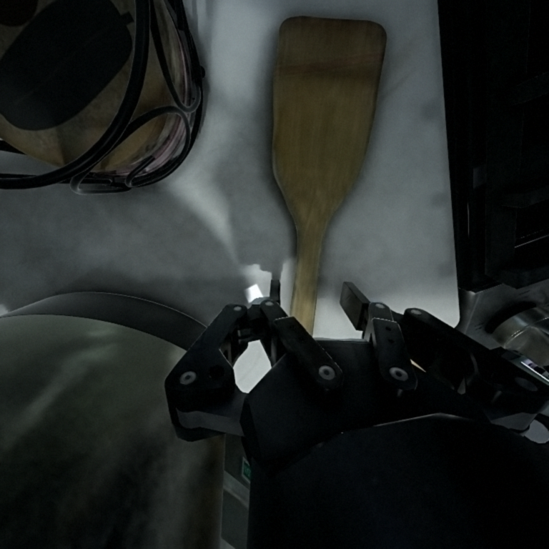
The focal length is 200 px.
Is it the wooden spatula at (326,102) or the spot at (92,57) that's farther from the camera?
the wooden spatula at (326,102)
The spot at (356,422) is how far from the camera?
6.1cm
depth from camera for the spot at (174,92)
8.0cm
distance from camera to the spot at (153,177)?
12.6cm
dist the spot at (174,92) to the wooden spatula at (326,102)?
8.8cm
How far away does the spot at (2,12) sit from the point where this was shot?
8.1cm
